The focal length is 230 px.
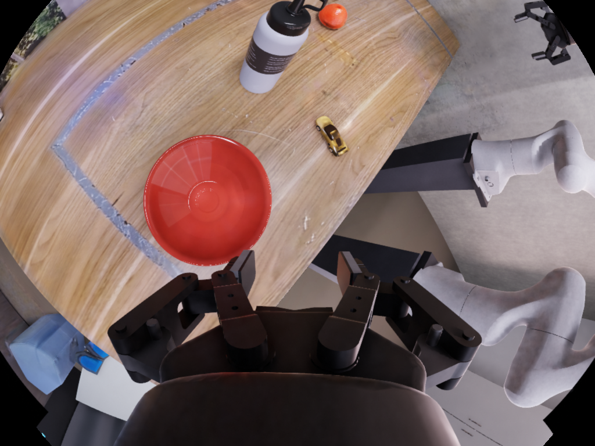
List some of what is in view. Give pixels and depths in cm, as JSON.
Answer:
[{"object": "red bowl", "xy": [209, 193], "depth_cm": 30.7}, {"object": "yellow toy car", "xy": [339, 144], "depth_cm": 36.9}, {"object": "white bottle", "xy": [260, 69], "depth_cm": 25.2}, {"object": "round fruit", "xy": [334, 15], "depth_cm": 31.7}]

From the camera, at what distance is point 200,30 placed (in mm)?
273

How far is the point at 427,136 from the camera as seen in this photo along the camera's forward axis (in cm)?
119.2

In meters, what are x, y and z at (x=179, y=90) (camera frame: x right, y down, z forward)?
(-0.181, -0.203, 0.278)

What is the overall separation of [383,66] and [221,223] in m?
0.49

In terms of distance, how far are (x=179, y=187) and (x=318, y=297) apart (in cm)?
126.6

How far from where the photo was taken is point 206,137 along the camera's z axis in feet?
0.84

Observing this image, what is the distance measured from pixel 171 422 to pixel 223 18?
0.49m

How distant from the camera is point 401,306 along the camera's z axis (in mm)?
101

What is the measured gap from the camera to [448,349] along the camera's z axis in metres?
0.06

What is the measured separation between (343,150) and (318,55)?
0.669ft

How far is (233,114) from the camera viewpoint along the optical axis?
31.5cm

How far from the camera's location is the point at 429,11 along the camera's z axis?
516mm

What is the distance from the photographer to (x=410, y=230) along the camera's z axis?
1678 mm

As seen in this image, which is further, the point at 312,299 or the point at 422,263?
the point at 312,299

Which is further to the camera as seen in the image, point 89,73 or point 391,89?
point 391,89

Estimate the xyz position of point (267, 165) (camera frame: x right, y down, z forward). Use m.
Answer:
(-0.046, -0.088, 0.342)

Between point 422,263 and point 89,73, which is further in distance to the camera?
point 422,263
